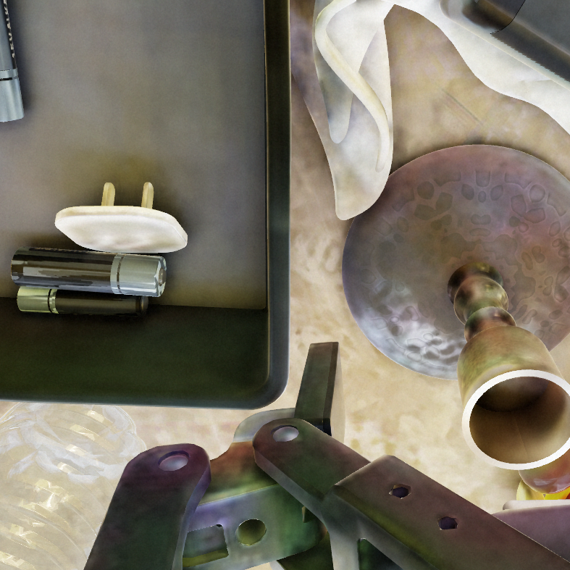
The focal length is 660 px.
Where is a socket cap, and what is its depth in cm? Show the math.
Position in the image: (127, 228)
Edges: (55, 217), (174, 217)
Span in pixels = 174 - 55 = 119 px
Real span ≈ 3.6 cm
Distance = focal length · real span / span in pixels = 660 · 3.6 / 119 = 20.0 cm
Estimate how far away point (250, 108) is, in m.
0.214
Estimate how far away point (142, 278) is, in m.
0.224
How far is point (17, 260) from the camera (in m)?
0.223
